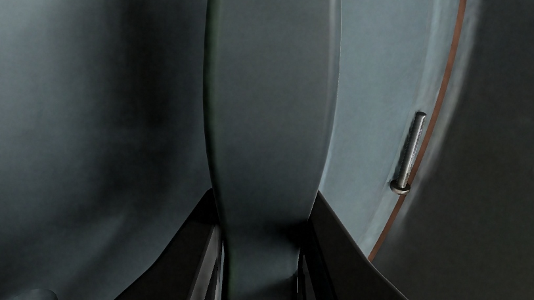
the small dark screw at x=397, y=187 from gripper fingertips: 10.0 centimeters
